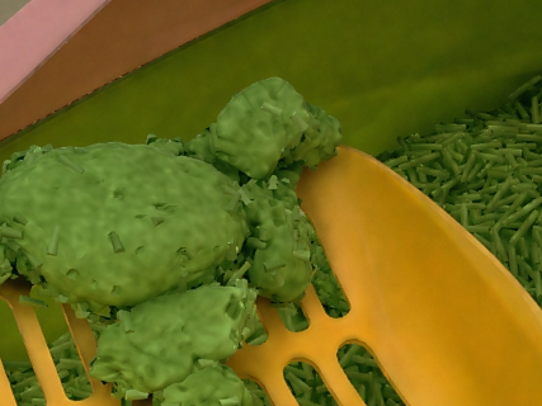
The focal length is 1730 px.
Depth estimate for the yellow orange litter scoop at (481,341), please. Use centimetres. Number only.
29.9
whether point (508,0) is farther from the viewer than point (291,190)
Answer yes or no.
yes
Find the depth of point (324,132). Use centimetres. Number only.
31.9
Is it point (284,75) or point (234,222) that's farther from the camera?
point (284,75)
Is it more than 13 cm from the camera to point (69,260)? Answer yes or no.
yes
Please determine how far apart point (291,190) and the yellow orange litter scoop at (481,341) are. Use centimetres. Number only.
4.3
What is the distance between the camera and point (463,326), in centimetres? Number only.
30.3
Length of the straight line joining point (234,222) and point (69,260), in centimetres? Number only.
3.0
